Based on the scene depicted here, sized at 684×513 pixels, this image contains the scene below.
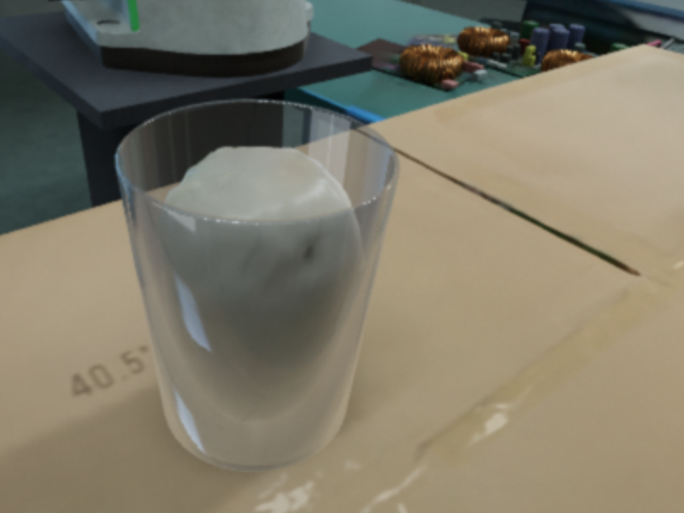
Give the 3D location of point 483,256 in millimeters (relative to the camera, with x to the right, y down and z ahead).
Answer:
(67, 0, 297)

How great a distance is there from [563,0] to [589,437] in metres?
1.080

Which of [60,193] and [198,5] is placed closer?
[198,5]

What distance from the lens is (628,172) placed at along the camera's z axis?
0.389 metres

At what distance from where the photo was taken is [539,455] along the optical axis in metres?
0.203

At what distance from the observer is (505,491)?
19.0 cm

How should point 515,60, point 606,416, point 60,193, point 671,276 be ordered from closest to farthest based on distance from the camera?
point 606,416
point 671,276
point 515,60
point 60,193

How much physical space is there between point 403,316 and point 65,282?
14.2cm

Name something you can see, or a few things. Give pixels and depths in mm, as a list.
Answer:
- clear tumbler (260, 372): 157 mm
- electronic component (437, 75): 861 mm

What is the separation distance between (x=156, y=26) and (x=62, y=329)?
256 millimetres

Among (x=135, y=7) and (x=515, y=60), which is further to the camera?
(x=515, y=60)

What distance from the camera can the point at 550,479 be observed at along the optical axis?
0.641ft

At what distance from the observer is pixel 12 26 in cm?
48.7

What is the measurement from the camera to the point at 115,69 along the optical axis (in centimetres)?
42.3

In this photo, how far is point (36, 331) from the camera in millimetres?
227

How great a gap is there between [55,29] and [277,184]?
0.430 m

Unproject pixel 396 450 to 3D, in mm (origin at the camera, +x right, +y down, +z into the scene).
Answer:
(17, 62, 198)

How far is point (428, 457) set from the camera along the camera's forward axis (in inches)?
7.78
